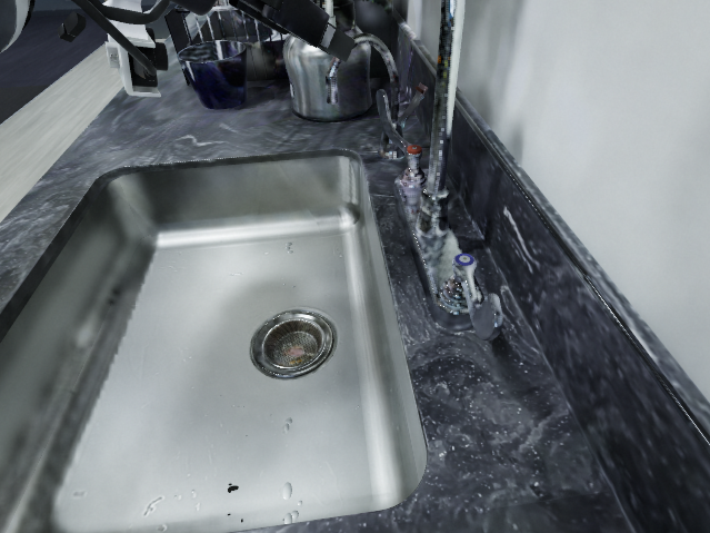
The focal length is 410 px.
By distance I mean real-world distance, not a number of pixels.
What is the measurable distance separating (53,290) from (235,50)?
1.836 ft

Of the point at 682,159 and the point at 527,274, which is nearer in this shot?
the point at 682,159

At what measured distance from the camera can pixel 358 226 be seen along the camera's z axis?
0.71m

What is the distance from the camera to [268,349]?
0.56 metres

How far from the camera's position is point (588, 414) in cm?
27.9

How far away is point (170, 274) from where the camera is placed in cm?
66.0

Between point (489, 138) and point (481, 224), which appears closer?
point (489, 138)

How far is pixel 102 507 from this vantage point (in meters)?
0.41

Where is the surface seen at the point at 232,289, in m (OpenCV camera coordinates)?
(-0.186, 0.037, 0.629)

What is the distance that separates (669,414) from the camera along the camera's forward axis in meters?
0.20

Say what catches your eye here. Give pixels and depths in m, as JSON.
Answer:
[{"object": "tap lever handle", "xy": [491, 327], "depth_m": 0.251}, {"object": "dark blue bowl", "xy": [222, 62], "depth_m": 0.729}, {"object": "sink strainer", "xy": [288, 349], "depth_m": 0.568}]

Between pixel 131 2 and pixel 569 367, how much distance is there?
1.374 feet

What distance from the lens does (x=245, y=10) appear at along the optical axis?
1.120ft

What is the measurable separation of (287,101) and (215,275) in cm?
38.2

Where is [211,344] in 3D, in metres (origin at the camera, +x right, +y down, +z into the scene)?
(-0.193, 0.106, 0.555)

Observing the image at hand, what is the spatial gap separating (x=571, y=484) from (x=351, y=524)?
0.497 feet

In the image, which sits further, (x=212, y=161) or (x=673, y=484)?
(x=212, y=161)

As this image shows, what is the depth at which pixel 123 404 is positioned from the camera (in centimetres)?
49.1
